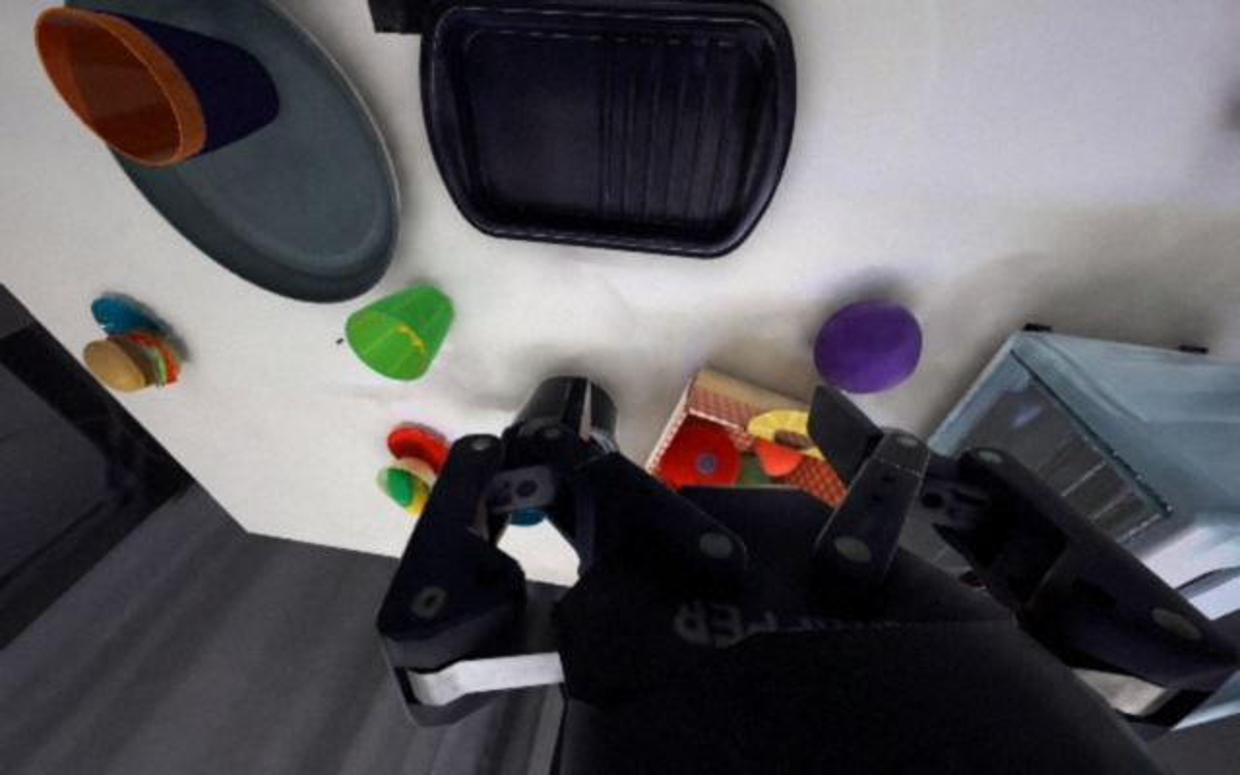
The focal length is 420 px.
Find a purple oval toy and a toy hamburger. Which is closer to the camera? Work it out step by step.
Purple oval toy: at (861, 363), depth ≈ 33.4 cm
Toy hamburger: at (117, 355), depth ≈ 48.7 cm
Comparison: 33.4 < 48.7
Answer: purple oval toy
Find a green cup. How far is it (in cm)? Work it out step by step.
Location: (431, 328)
Edges: (386, 296), (424, 371)
Apparent size = √((424 − 386)² + (371 − 296)²) = 84 px
Real size ≈ 7.6 cm
Depth = focal length × real size / apparent size = 420 × 7.6 / 84 = 38.0 cm
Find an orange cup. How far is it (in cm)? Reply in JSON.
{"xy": [95, 76], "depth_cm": 27.2}
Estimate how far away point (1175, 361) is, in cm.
30.8
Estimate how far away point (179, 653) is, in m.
1.108
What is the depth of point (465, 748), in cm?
100.0
